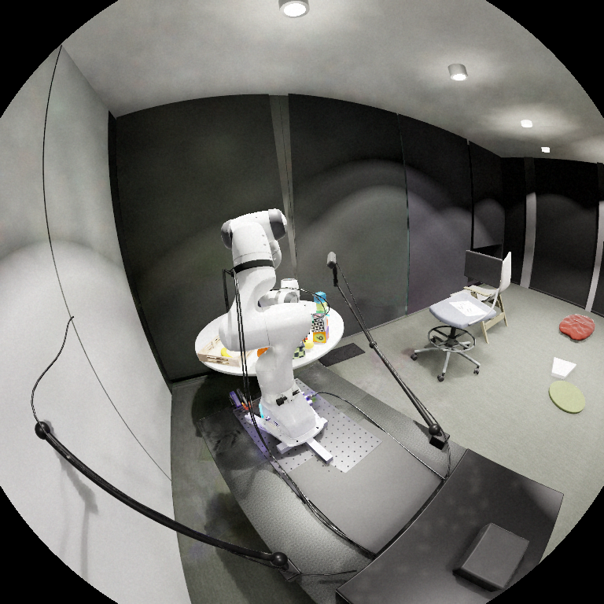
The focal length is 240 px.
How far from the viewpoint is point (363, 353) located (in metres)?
2.453

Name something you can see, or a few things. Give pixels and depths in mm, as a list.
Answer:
- chair [482,267]: 1735 mm

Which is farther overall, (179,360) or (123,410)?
(179,360)

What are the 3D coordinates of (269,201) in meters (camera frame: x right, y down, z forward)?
(-0.284, -0.872, 1.984)

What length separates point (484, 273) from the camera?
5.668 feet

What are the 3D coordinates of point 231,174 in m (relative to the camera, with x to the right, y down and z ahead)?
(-0.589, -1.070, 1.789)

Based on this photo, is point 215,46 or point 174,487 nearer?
point 215,46

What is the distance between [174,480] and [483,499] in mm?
1714

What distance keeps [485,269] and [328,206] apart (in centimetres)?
156.9

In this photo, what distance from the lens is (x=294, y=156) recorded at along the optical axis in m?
1.897

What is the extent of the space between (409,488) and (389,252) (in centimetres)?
253.1

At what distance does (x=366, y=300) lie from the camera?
2716 millimetres

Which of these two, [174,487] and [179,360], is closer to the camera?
[174,487]

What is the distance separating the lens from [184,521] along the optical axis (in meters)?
0.896

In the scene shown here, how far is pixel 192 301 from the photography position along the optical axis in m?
2.013

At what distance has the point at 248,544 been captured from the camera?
2.654ft

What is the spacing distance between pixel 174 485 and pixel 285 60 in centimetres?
300.6

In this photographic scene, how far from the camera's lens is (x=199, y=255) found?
1.917m
